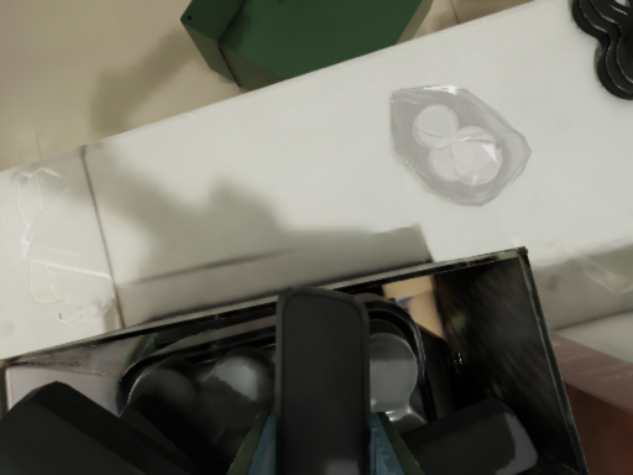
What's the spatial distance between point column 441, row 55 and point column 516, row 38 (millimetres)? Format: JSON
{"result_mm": 69}

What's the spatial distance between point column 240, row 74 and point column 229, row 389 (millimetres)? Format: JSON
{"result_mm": 912}

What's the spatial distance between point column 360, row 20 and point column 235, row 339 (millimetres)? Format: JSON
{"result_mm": 840}

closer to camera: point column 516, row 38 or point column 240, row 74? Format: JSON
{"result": "point column 516, row 38"}

